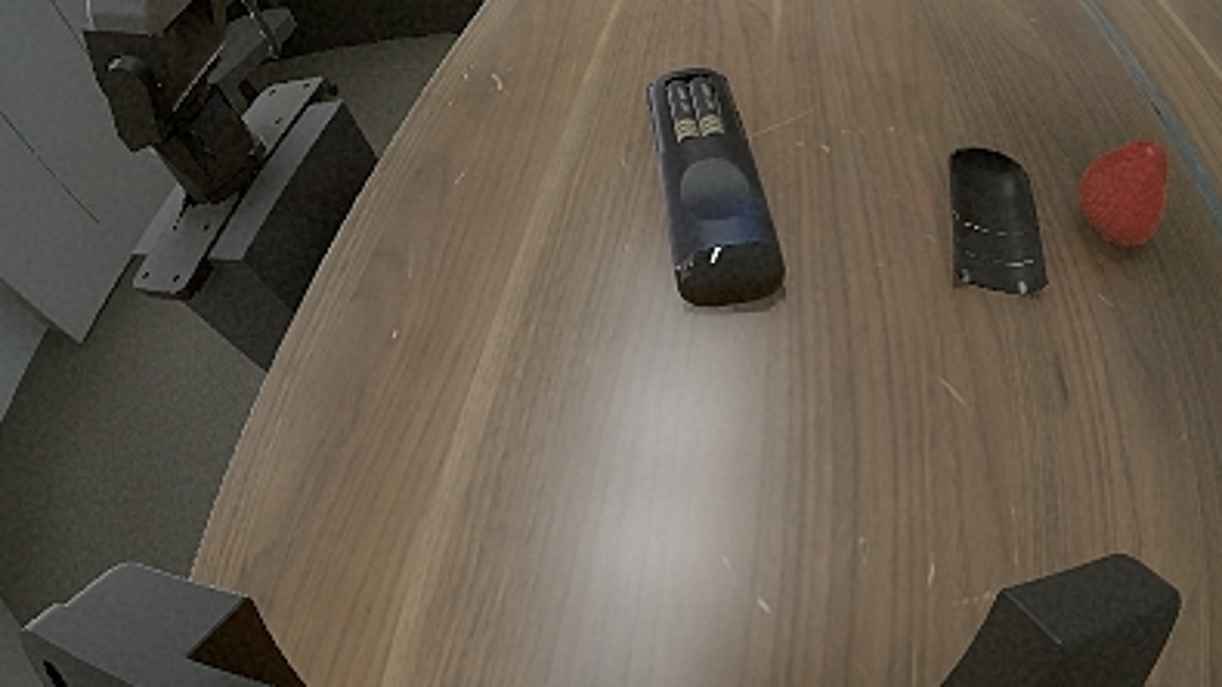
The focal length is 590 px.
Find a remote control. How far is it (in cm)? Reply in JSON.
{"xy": [700, 184], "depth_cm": 23.2}
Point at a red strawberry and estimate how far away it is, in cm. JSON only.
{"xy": [1124, 196], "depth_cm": 17.5}
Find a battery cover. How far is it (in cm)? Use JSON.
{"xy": [991, 184], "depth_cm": 22.5}
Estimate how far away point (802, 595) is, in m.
0.15
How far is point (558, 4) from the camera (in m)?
0.39
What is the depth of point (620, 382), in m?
0.21
